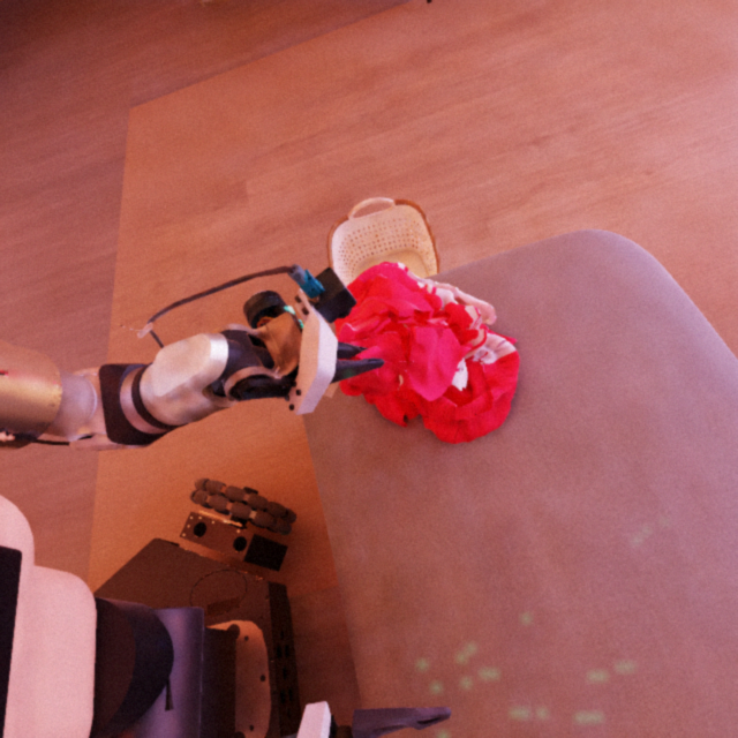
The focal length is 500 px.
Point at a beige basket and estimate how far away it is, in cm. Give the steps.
Position in the image: (430, 262)
Opposite edges: (326, 244), (434, 234)
Size in the image = √((434 - 326)² + (244 - 234)²) = 108 px
True size ≈ 24.6 cm
Depth = focal length · true size / size in the image = 500 · 24.6 / 108 = 113.9 cm
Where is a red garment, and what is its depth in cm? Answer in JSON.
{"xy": [412, 306], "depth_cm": 55.0}
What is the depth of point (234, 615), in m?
0.816
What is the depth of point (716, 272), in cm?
104.1
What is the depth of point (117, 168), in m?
1.765
